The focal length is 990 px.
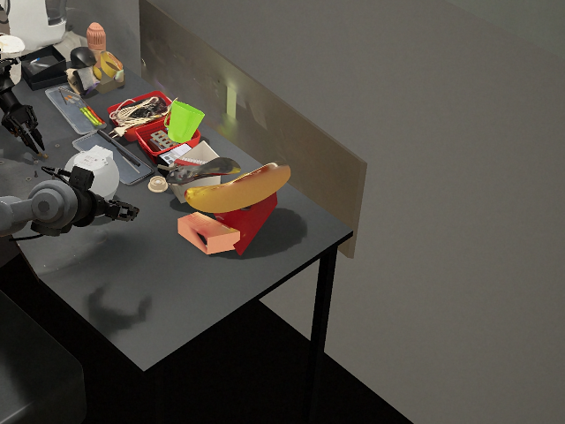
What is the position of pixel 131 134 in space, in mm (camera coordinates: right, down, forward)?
(-415, -213, 2737)

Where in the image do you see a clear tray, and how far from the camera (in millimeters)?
(83, 125), 2798 millimeters

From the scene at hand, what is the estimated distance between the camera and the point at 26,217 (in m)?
1.888

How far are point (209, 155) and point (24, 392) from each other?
814 millimetres

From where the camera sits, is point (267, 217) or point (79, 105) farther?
point (79, 105)

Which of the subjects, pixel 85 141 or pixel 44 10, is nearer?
pixel 85 141

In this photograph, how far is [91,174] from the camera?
6.511ft

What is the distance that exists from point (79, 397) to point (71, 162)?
28.65 inches

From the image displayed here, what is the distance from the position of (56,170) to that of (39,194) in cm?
13.3

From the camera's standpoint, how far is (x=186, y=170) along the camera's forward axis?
2.525 metres

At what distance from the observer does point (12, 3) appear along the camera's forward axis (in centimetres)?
292.5

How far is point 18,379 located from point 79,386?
16.3 cm

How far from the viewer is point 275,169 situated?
243.3cm

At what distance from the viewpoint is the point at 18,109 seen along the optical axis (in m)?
2.611

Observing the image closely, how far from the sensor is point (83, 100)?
9.475ft

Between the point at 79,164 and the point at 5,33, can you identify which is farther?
the point at 5,33

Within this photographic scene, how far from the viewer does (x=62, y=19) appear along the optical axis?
3070mm

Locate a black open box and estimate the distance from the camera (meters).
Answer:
(49, 61), 2.998 meters

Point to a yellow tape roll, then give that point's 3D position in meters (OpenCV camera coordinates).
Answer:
(117,74), at (-0.484, -0.403, 2.916)

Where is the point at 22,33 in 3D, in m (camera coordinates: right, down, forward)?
(-0.792, -0.545, 3.025)
